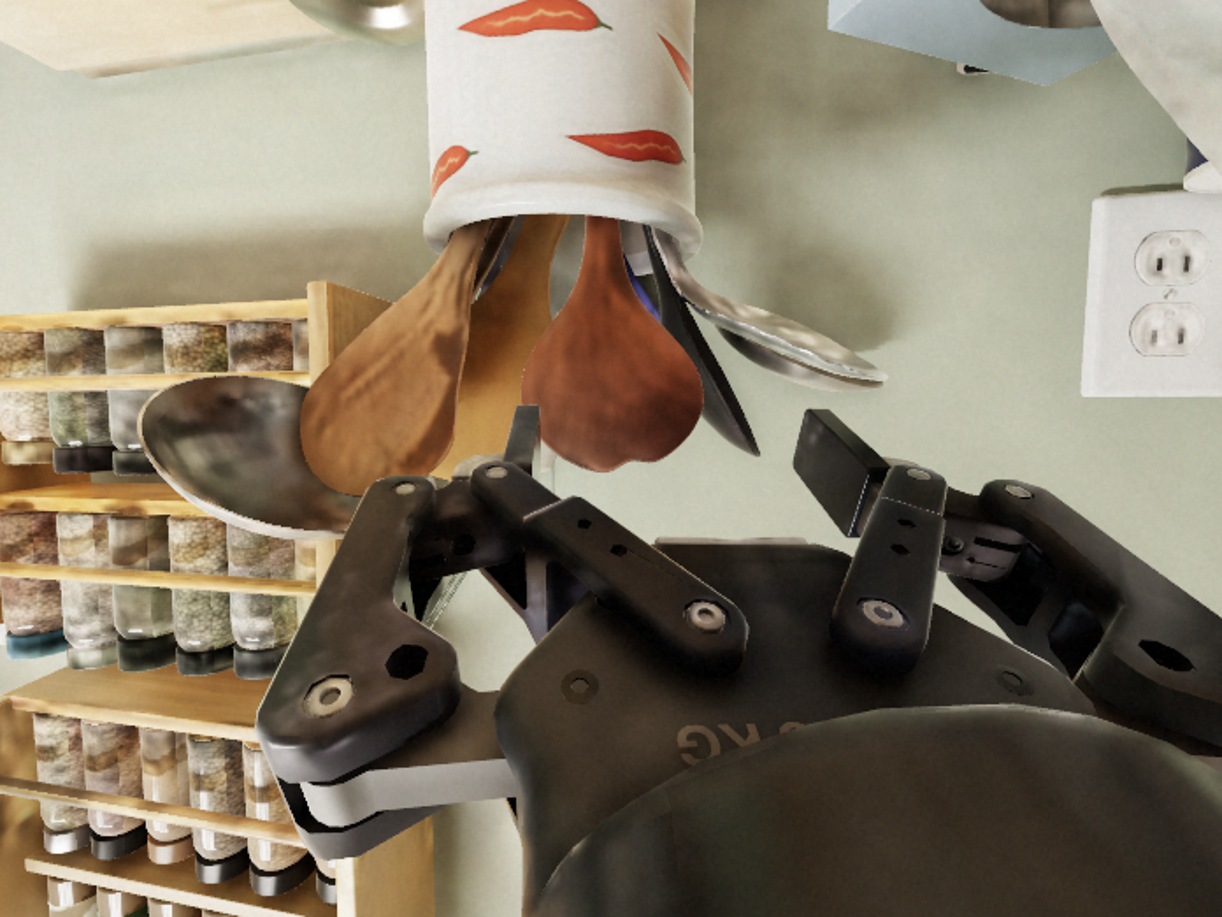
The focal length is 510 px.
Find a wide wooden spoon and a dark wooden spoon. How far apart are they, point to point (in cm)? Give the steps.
Wide wooden spoon: pixel (399, 359), depth ≈ 22.0 cm
Dark wooden spoon: pixel (583, 373), depth ≈ 18.4 cm
Offset across the image ≈ 8.0 cm
Depth offset = 22.0 − 18.4 = 3.6 cm
Straight-line distance = √(offset across the image² + depth offset²) = √(8.0² + 3.6²) = 8.8 cm
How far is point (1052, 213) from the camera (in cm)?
29.9
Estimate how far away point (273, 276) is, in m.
0.395
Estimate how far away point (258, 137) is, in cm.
38.9
